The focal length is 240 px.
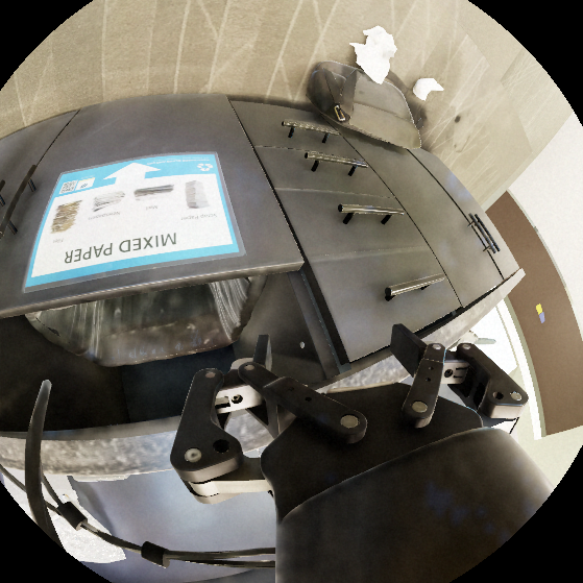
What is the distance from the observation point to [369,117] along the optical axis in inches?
21.13

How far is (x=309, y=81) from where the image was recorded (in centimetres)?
57.3

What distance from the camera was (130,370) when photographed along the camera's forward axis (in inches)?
25.18

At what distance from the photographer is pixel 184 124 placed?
1.233 ft

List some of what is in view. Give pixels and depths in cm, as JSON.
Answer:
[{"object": "cabinet drawer", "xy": [360, 291], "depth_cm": 30.2}, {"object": "dark grey panel", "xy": [122, 194], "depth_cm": 24.6}]

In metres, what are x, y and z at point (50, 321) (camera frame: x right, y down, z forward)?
(-0.395, 0.054, 0.239)

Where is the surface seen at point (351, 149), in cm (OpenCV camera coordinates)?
(16.8, -38.2, 54.3)

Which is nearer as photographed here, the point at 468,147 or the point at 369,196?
the point at 369,196

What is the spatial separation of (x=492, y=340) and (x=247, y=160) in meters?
1.258

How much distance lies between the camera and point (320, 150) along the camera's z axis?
1.555ft

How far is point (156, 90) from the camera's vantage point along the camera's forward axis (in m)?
0.436

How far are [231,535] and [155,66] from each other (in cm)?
149.4

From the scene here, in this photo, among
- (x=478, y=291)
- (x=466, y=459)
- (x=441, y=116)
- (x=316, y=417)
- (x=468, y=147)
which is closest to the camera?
(x=466, y=459)

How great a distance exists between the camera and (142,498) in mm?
445

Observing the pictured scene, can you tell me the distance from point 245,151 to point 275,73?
0.470m

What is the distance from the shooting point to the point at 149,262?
0.222 metres

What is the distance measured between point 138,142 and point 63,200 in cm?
18.7
